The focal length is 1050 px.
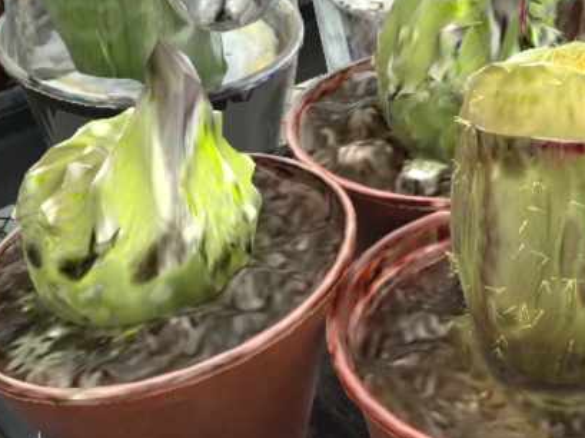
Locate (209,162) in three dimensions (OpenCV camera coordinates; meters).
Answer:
(-0.018, -0.013, 0.234)

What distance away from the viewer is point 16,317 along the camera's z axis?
248 millimetres

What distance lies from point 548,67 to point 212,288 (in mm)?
89

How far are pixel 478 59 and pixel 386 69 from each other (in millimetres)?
30

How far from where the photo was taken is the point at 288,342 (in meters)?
0.226

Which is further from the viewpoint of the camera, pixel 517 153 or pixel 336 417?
pixel 336 417

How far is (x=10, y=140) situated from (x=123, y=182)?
0.174m

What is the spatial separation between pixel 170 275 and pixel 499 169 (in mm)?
75

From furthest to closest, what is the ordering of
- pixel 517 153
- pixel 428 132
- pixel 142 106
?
1. pixel 428 132
2. pixel 142 106
3. pixel 517 153

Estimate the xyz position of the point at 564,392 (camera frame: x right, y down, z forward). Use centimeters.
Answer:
(5.8, 3.7, 22.4)

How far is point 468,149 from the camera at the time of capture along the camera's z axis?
0.205m

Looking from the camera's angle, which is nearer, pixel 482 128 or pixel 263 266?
pixel 482 128

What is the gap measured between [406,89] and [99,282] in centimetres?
10.7

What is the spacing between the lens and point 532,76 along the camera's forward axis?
0.653 feet

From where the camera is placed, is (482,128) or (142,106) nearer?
(482,128)

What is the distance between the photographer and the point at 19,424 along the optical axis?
9.49 inches

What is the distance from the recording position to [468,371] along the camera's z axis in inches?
9.11

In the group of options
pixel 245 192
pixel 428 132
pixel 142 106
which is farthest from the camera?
pixel 428 132

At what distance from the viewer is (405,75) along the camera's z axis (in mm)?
291

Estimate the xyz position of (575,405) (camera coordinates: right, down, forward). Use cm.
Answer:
(6.0, 3.9, 22.0)

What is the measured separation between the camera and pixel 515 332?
8.56 inches

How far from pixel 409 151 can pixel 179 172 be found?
9.6 centimetres

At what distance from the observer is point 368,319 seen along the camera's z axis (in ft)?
0.830
